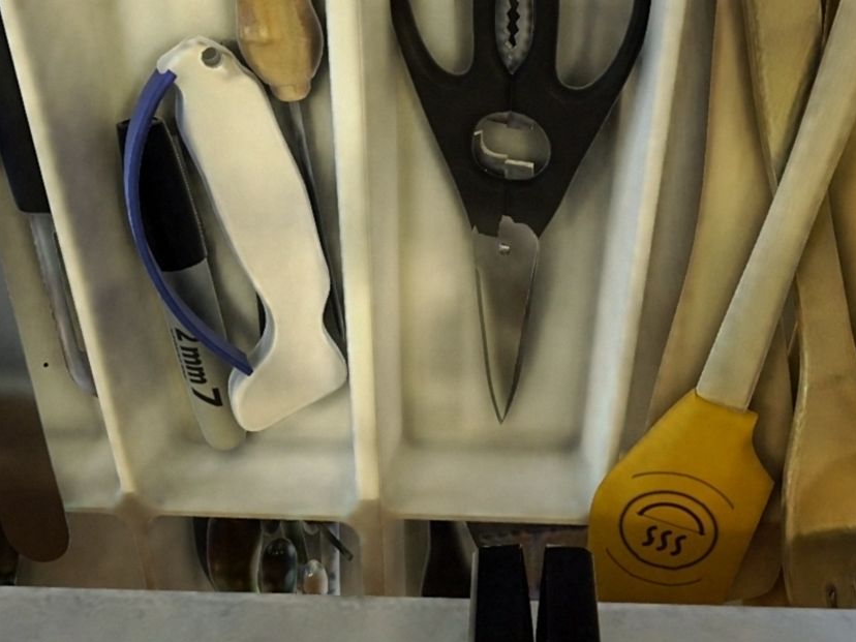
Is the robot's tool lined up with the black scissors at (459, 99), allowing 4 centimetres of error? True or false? True
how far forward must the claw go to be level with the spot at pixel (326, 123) 21.7 centimetres
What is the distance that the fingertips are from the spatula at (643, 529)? 21.3 centimetres
